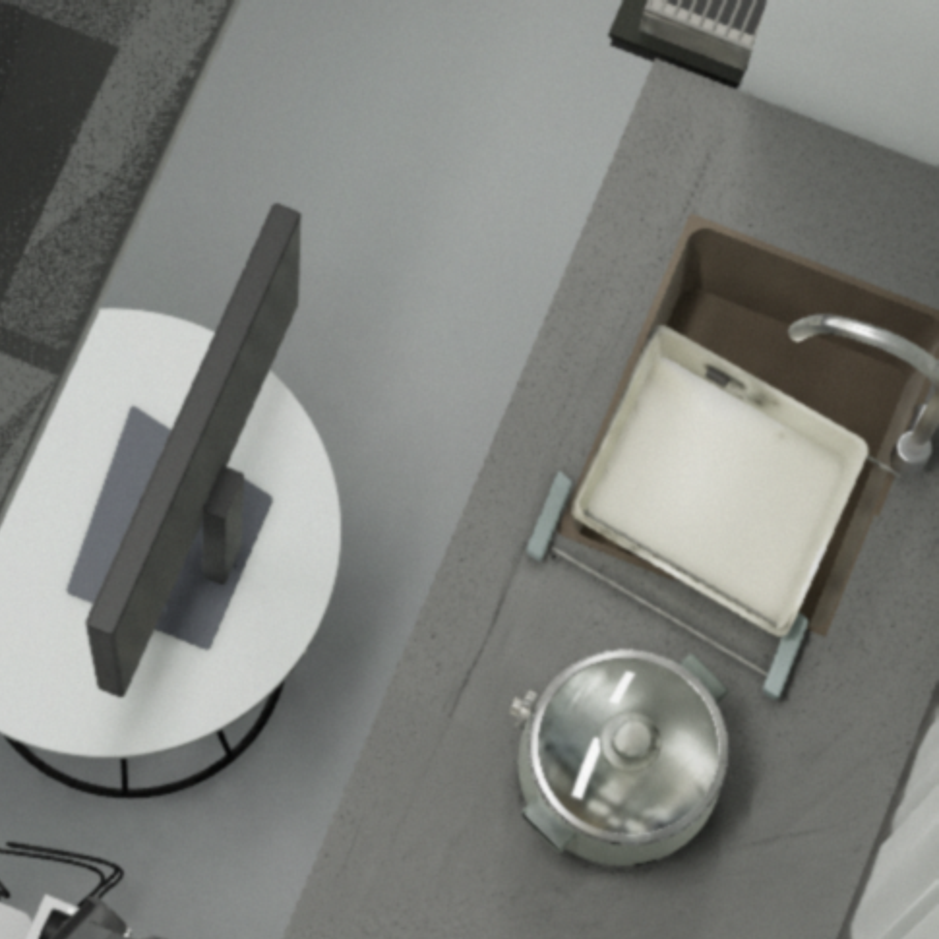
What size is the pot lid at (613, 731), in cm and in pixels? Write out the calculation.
Physical size: about 23.2 cm
Endpoints: (559, 677), (698, 816)
Apparent size = sqrt((698 - 559)^2 + (816 - 677)^2) = 197 px
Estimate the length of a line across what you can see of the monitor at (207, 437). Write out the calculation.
Physical size: about 60.1 cm
Endpoints: (116, 694), (289, 207)
Apparent size = sqrt((289 - 116)^2 + (694 - 207)^2) = 517 px
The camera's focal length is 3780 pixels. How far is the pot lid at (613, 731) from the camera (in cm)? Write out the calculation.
Depth = focal length * physical size / apparent size = 3780 * 23.2 / 197 = 445.2 cm
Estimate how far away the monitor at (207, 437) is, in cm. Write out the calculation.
Depth = focal length * physical size / apparent size = 3780 * 60.1 / 517 = 439.4 cm
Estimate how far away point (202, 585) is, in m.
4.811
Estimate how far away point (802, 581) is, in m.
4.611
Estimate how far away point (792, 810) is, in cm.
458.4
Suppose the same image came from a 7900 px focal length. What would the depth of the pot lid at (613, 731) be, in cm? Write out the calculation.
Depth = focal length * physical size / apparent size = 7900 * 23.2 / 197 = 930.4 cm
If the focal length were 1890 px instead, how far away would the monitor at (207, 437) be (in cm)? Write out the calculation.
Depth = focal length * physical size / apparent size = 1890 * 60.1 / 517 = 219.7 cm
